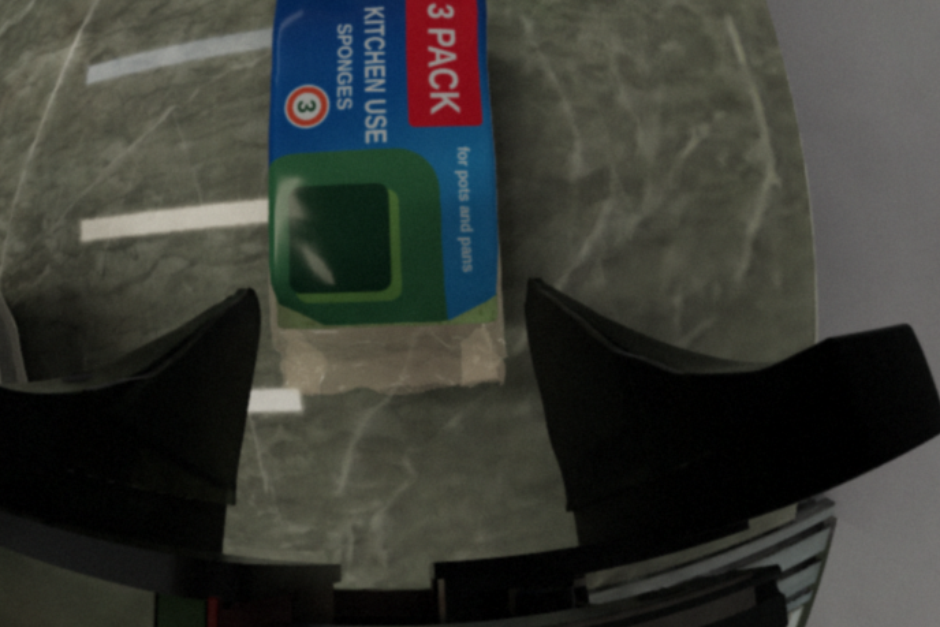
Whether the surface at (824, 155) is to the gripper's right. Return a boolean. true
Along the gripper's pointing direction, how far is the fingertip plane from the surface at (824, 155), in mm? 104 mm
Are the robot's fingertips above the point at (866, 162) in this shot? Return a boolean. false
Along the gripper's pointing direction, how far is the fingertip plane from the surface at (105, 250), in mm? 51 mm
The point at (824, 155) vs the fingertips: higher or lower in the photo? higher
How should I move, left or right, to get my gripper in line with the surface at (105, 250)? left
